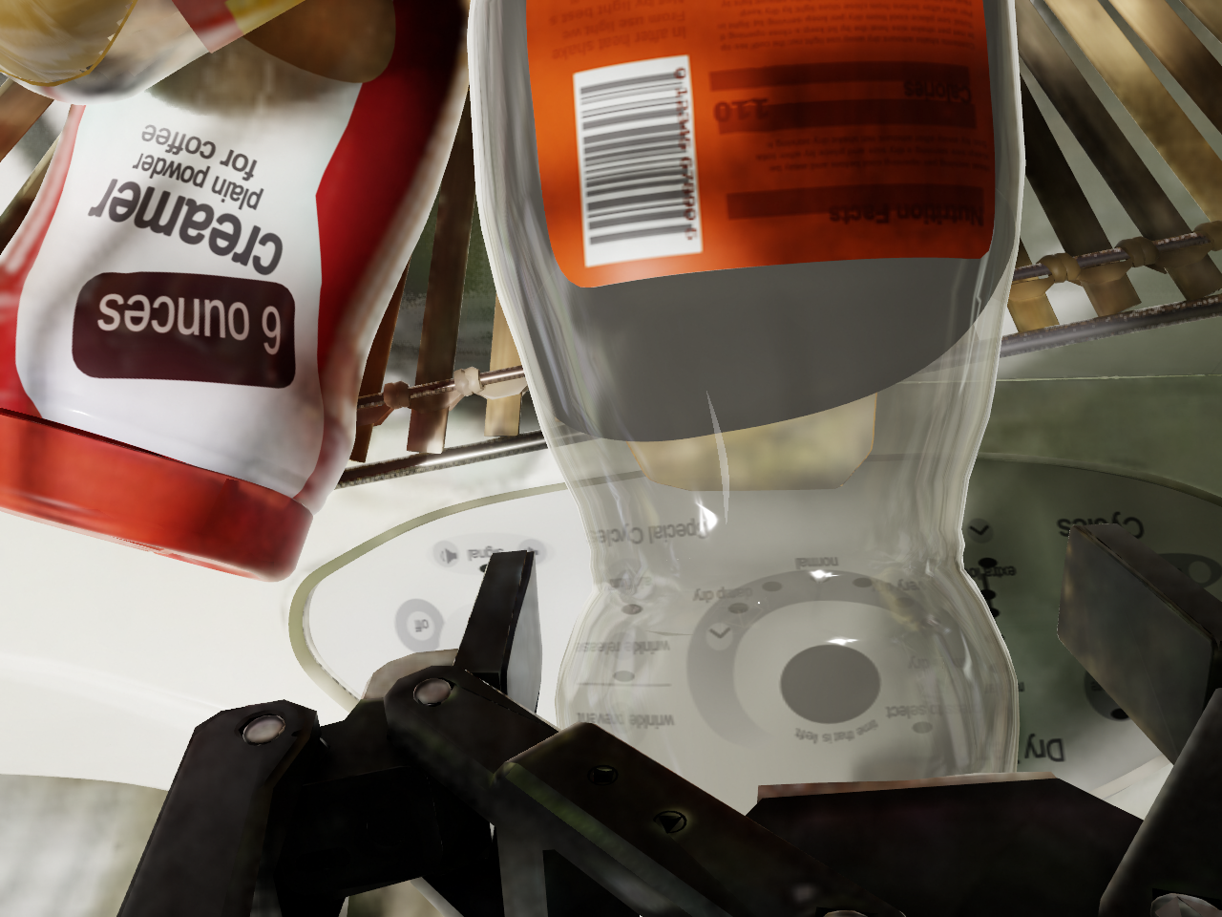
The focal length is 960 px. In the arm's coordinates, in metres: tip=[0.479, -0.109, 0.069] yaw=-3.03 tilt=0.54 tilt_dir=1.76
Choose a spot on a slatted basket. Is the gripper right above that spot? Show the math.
Slatted basket: at (1193, 165)
Where the gripper would land: (748, 395)
Error right in the picture ≈ 0.099 m
Error up in the picture ≈ 0.020 m
Picture right, in the arm's axes = (cos(yaw), sin(yaw)) = (cos(-3.03), sin(-3.03)) = (-0.994, -0.111)
Picture up, in the arm's axes = (-sin(yaw), cos(yaw)) = (0.111, -0.994)
Move = error right × picture right + error up × picture up = 0.099 × (-0.994, -0.111) + 0.020 × (0.111, -0.994) = (-0.096, -0.031) m
Target = tip + move = (0.479, -0.109) + (-0.096, -0.031) = (0.383, -0.140) m
Distance to move = √((-0.096)² + (-0.031)²) = 0.101 m
Lined up (within 0.02 m)? 0.101 ≥ 0.02, so no
